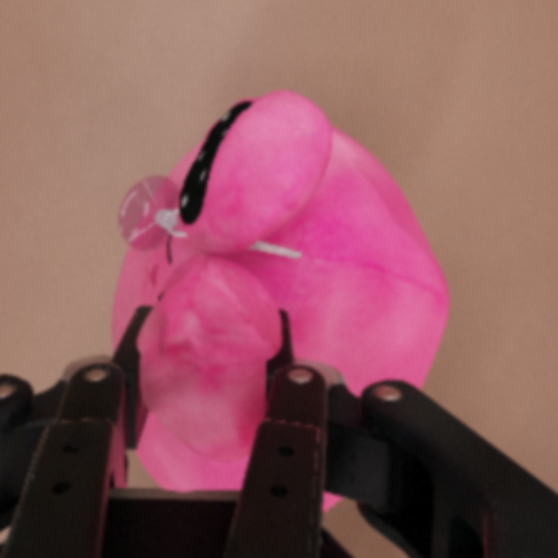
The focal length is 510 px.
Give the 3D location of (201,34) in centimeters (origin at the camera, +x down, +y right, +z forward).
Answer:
(-18.4, -5.8, 34.3)

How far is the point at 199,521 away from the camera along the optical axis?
89mm

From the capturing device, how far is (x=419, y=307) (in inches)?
7.78

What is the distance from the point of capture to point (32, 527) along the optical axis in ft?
0.25

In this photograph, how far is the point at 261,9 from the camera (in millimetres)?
342

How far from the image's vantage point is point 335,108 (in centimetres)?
37.4

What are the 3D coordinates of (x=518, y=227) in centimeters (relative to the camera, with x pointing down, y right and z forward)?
(-5.1, 19.1, 42.5)

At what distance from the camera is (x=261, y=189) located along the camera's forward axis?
144 millimetres

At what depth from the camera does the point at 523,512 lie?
0.297 feet

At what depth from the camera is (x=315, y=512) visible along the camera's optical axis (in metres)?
0.08

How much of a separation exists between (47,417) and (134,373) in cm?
2.1

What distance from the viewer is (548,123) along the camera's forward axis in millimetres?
398

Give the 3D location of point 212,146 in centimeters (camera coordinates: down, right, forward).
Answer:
(-4.6, -2.3, 16.3)
